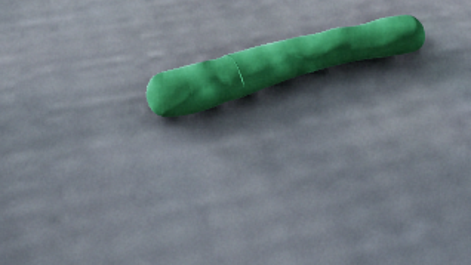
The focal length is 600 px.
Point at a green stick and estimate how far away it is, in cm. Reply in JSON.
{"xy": [378, 37], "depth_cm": 18.5}
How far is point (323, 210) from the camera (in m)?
0.15
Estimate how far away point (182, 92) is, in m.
0.17
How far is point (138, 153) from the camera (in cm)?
16.4
